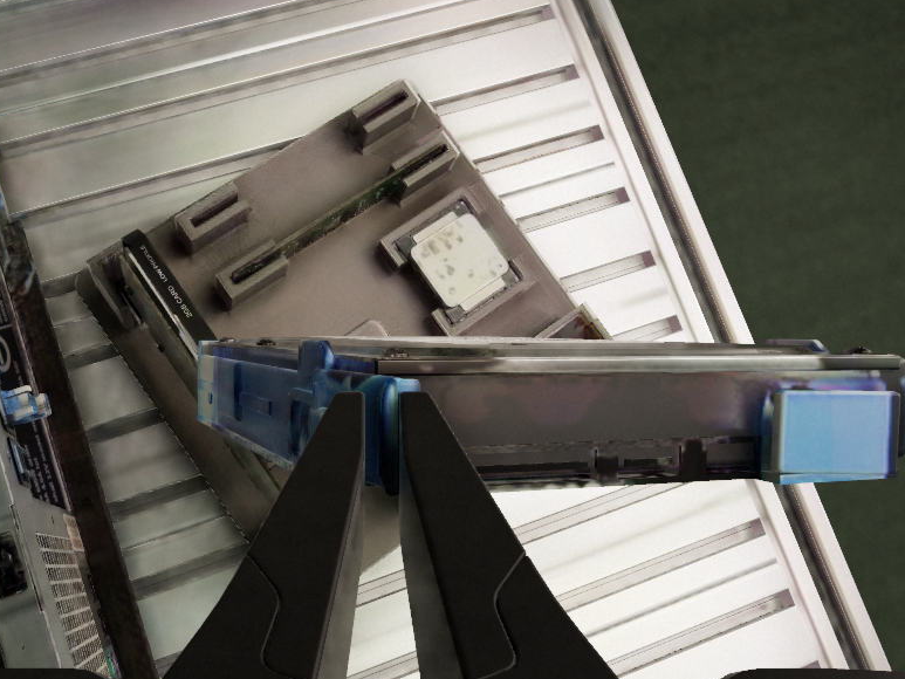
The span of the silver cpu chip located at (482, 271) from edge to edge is 1.7 inches.
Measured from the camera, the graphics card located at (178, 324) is 17.5 inches away.
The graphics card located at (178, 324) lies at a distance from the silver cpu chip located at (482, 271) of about 6.8 inches.
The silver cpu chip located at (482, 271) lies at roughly 21.0 inches from the camera.
